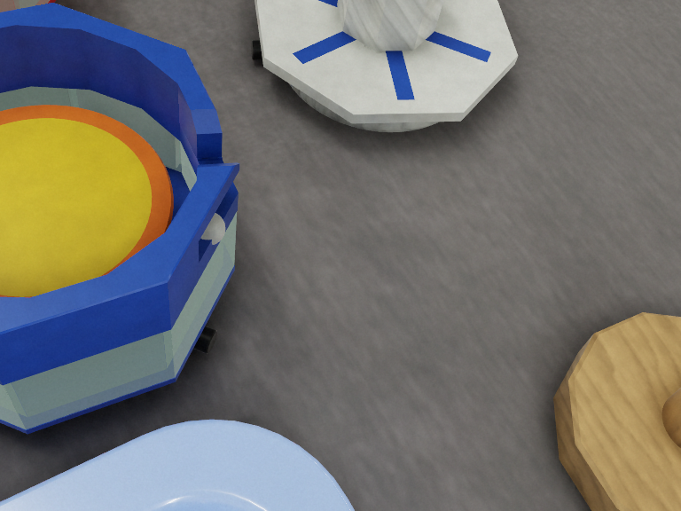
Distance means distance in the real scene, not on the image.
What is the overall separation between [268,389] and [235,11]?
0.430ft

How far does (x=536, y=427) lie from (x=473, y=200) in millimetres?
68

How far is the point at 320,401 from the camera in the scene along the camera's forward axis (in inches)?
7.54

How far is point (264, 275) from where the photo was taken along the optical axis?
0.208 m

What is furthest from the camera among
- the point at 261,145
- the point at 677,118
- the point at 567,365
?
the point at 677,118

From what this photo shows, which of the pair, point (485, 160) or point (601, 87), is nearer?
point (485, 160)

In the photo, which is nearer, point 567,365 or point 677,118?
point 567,365

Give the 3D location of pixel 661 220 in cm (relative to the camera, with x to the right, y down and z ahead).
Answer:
(9.2, -1.0, 23.6)

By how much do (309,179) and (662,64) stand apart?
13.3cm

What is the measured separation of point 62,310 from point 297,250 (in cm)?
8.6

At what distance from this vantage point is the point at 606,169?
24.5 cm

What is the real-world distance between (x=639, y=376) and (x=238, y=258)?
0.335 feet

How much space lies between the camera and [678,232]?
0.770 feet

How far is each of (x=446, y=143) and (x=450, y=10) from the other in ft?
0.141

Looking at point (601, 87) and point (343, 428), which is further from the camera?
point (601, 87)

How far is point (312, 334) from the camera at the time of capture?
201 mm

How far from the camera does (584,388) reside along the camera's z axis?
0.621 ft

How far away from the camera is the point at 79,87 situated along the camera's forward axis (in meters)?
0.187

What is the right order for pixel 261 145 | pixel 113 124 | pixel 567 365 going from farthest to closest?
pixel 261 145 > pixel 567 365 > pixel 113 124

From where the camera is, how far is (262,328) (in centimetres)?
20.0

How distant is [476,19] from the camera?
250 mm

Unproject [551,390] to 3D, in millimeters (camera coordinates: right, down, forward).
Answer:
(52, 33, 201)

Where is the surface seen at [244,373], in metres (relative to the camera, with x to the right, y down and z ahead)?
(-0.023, 0.028, 0.193)
